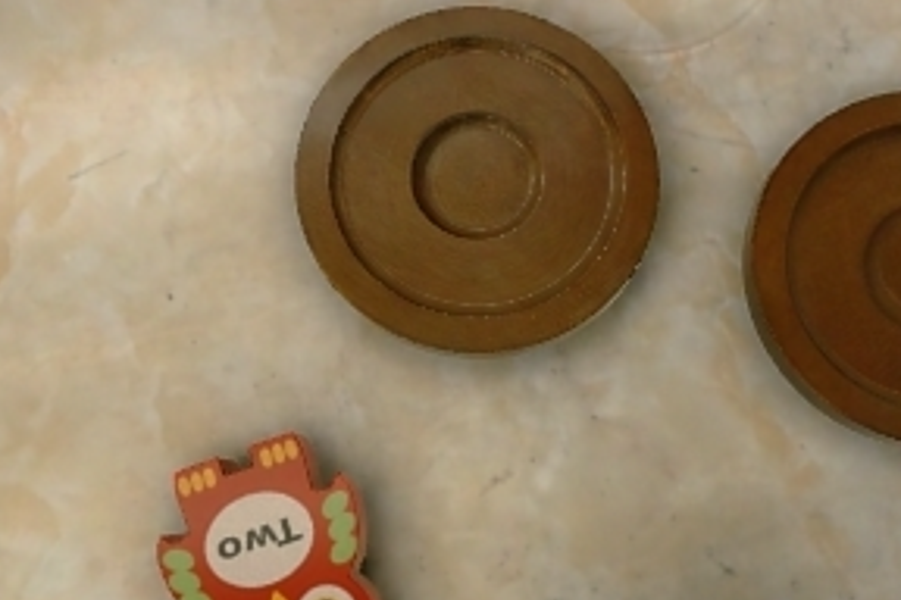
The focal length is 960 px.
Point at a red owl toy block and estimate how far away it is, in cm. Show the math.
Pixel: (258, 539)
Edge pixels: (172, 596), (365, 545)
Apparent span = √((365 − 172)² + (596 − 545)²) = 200 px
Actual span ≈ 5.4 cm
Distance = focal length × actual span ÷ apparent span = 960 × 5.4 ÷ 200 = 25.9 cm
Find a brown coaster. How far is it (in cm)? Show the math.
Pixel: (423, 232)
Edge pixels: (350, 56), (603, 309)
Apparent span = √((603 − 350)² + (309 − 56)²) = 358 px
Actual span ≈ 11.1 cm
Distance = focal length × actual span ÷ apparent span = 960 × 11.1 ÷ 358 = 29.8 cm
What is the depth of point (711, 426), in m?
0.290
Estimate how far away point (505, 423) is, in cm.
28.9
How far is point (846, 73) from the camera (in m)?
0.312
